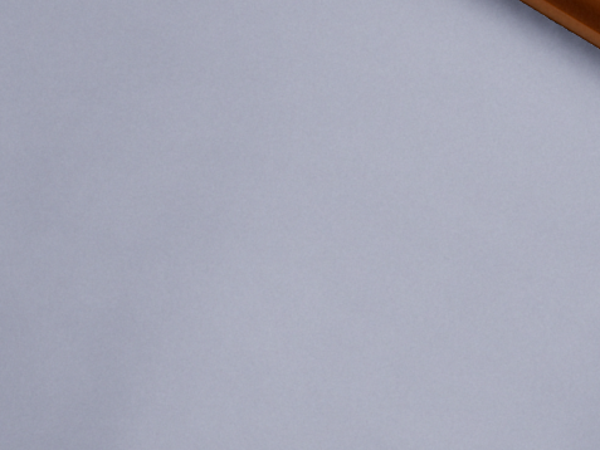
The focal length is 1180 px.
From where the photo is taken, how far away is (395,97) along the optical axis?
9.69 inches

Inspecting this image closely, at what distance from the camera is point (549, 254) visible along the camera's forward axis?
0.813 feet

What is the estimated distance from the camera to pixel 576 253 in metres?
0.247

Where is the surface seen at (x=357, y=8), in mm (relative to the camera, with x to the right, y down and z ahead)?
(12, -45, 244)

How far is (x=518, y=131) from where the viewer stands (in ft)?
0.802

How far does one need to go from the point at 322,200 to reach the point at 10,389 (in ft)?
0.256

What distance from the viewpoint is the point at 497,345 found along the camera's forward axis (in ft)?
0.827

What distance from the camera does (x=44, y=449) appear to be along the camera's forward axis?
265mm

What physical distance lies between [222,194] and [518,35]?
70 millimetres

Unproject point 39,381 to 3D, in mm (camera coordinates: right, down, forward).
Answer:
(-55, 33, 263)

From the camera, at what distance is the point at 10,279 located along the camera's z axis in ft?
0.854

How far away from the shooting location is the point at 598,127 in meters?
0.243

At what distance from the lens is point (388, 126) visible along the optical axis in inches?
9.73

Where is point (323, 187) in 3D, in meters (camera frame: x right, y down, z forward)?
(0.005, -0.008, 0.251)

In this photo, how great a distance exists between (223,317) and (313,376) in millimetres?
23
